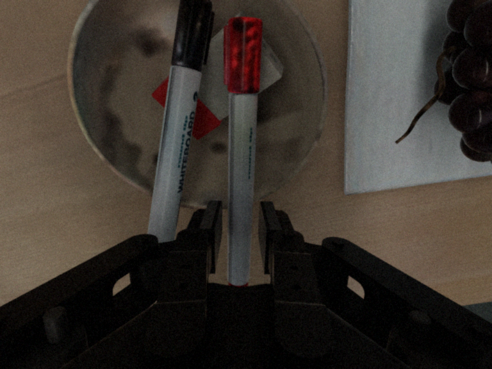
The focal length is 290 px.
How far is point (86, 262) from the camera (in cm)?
9.6
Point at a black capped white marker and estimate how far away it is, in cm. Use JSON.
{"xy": [174, 161], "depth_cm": 14.5}
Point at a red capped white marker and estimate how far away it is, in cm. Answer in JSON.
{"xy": [241, 151], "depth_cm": 14.1}
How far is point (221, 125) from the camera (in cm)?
19.4
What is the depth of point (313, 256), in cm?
11.2
